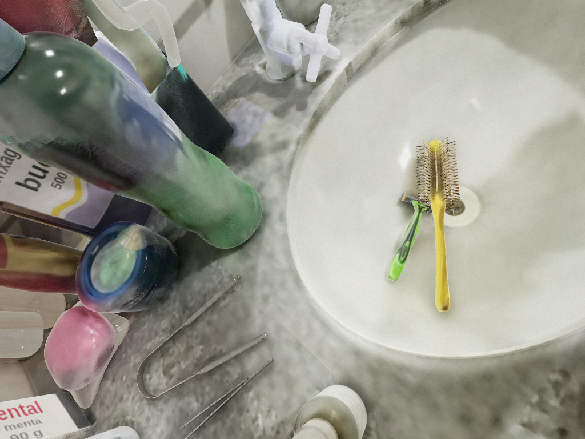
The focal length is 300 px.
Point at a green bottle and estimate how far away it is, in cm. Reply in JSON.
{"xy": [139, 146], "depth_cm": 15.0}
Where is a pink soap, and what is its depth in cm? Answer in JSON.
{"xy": [72, 360], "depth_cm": 25.1}
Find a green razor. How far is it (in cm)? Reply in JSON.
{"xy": [404, 250], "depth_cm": 32.1}
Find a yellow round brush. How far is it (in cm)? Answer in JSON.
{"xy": [441, 287], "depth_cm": 27.8}
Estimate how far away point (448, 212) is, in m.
0.384
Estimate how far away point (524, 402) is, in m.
0.176
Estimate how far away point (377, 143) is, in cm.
37.5
